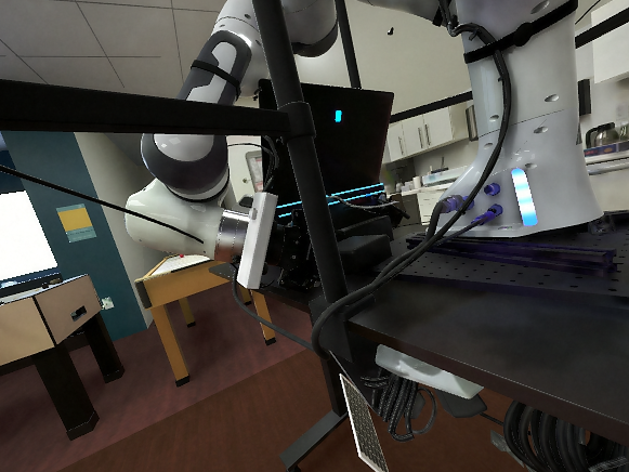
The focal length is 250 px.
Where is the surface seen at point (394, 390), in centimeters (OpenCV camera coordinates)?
(12.1, 23.4, 36.5)

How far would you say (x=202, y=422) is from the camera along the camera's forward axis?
1.27 m

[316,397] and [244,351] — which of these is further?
[244,351]

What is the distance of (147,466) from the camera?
1.10 metres

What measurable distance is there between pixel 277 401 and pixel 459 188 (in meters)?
1.38

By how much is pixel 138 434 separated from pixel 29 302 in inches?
35.15

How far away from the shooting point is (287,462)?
2.830ft

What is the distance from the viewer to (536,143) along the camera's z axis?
31.6 cm

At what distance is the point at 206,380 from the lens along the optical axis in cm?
163.4

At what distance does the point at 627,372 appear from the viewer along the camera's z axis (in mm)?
157

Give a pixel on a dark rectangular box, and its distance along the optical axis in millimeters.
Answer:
(369,247), 454 millimeters

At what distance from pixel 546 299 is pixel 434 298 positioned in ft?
0.36

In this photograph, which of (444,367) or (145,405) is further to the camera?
(145,405)

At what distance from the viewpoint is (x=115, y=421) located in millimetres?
1451

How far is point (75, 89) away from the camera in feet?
0.57

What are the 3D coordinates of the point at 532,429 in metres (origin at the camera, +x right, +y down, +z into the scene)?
(0.241, 0.214, 0.263)

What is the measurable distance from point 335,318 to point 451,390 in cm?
14.7

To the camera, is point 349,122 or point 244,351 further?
point 244,351
